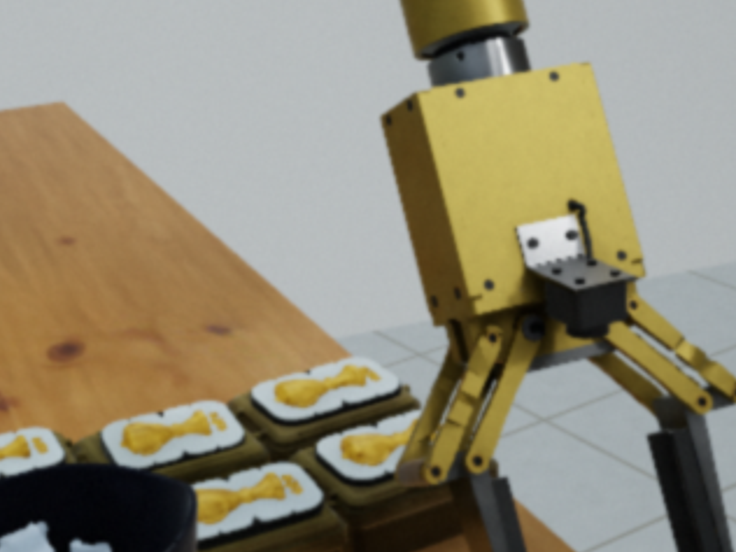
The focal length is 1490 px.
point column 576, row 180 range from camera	62.4 cm.
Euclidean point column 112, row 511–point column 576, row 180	23.4 cm.
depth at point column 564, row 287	58.4 cm.
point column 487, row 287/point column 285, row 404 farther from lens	Point column 285, row 404.
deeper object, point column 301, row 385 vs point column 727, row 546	Point column 301, row 385.
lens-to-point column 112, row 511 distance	61.2 cm.
